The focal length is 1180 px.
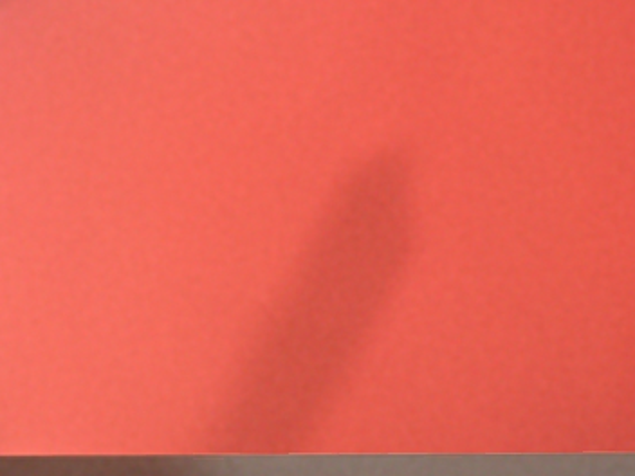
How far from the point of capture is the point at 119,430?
0.751 ft

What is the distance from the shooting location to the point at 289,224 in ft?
0.669

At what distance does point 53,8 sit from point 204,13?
24mm

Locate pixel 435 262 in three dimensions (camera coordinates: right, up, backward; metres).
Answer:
(0.021, -0.004, -0.206)

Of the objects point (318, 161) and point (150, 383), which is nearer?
point (318, 161)

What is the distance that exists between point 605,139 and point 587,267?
0.025 m

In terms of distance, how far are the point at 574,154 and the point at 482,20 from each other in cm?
2.8

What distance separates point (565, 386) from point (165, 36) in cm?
9.6

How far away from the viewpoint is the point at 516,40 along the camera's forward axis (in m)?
0.185

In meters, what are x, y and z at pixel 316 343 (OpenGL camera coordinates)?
(0.000, -0.019, -0.216)

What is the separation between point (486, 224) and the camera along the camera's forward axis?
0.662ft

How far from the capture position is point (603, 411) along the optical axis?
220 millimetres

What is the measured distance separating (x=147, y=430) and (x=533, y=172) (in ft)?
0.292

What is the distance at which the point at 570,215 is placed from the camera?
0.200 meters

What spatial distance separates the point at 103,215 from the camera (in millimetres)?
205

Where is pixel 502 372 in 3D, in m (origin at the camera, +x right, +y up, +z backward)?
(0.034, -0.025, -0.217)

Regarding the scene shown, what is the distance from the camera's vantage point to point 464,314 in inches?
8.31

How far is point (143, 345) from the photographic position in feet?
0.717
